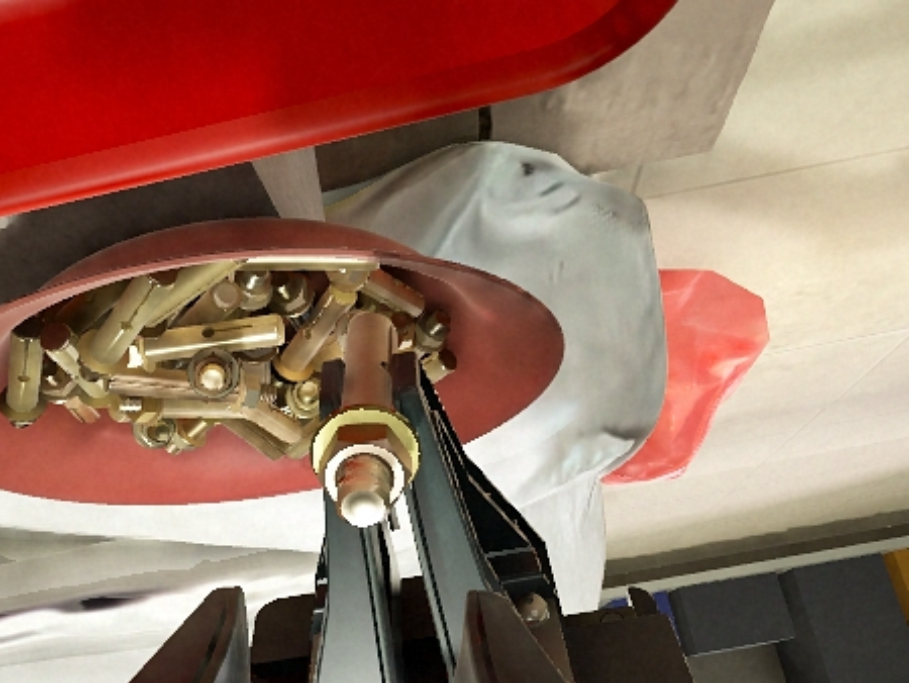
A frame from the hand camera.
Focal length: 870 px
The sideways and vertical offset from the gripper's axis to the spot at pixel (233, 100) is 3cm left and 4cm up.
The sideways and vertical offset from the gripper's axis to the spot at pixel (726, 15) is 15cm right and 2cm up.
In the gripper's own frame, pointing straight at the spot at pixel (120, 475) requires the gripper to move down.
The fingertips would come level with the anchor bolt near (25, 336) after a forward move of 17cm.
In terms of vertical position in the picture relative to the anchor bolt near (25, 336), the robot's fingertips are further down.
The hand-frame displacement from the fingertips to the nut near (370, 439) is 0cm right, 1cm up and 3cm forward.
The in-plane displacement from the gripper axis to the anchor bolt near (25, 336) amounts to 11cm left and 5cm down.
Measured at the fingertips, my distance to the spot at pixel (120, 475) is 30cm.
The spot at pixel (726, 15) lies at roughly 37cm from the camera.
